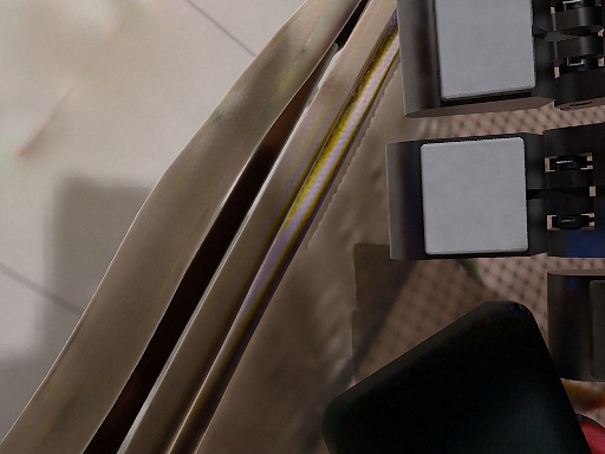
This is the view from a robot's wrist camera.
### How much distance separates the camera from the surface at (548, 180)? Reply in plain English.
Maybe 133mm.

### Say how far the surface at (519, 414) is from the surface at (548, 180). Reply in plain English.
Estimated: 60mm.

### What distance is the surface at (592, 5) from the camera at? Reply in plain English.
About 126mm from the camera.

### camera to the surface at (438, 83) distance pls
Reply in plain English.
Roughly 125mm from the viewpoint.

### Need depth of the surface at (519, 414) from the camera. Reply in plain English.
Close to 141mm.

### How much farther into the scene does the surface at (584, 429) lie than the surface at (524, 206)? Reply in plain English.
About 155mm.

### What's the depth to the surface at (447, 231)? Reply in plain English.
The camera is 128mm from the surface at (447, 231).

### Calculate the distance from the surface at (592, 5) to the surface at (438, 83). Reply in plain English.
roughly 40mm

